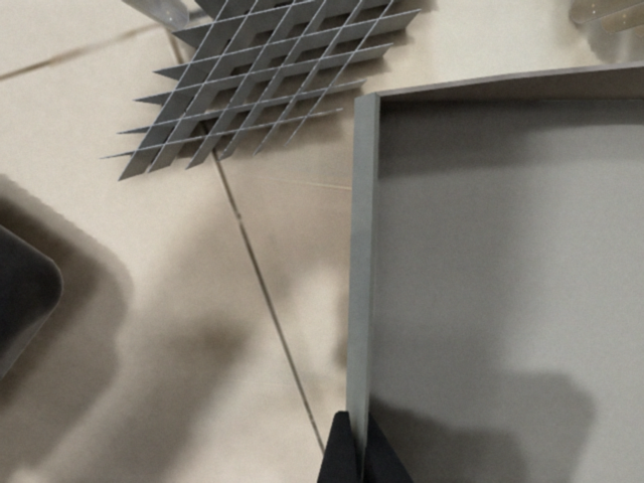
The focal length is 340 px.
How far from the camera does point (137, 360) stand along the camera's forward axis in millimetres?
284

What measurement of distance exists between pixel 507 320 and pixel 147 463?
367 millimetres

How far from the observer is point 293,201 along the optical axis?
240 mm

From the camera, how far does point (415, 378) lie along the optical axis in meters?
0.105

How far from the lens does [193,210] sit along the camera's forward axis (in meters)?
0.241

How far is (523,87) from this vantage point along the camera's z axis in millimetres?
61

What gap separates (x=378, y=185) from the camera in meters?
0.084

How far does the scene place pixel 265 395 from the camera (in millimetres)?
298

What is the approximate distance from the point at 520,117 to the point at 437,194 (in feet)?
0.082

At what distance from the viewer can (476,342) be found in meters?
0.100

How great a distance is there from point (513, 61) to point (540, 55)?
0.017m

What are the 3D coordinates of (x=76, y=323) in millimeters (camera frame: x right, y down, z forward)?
(-194, 65, 271)

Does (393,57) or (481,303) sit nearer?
(481,303)

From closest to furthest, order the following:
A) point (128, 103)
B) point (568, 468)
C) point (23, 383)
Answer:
1. point (568, 468)
2. point (128, 103)
3. point (23, 383)

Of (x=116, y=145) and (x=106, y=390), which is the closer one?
(x=116, y=145)

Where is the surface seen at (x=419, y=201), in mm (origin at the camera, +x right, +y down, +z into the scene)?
(24, -10, 86)

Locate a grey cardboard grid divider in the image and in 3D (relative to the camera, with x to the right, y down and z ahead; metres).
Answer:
(219, 64), at (-0.055, -0.095, 0.185)

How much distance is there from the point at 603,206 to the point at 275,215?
7.43 inches
